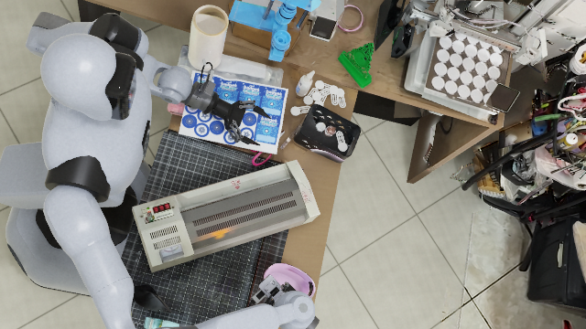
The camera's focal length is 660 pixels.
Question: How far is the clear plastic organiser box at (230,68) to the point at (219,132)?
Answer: 0.7 feet

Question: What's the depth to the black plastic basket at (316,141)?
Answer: 6.9 feet

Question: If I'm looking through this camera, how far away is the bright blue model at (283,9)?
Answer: 6.4 feet

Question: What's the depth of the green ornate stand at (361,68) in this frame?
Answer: 7.0 feet

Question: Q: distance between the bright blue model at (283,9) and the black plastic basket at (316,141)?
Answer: 1.4 feet

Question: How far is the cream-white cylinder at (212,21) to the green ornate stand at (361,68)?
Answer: 1.7 feet

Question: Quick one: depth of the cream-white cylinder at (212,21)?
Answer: 6.3 feet

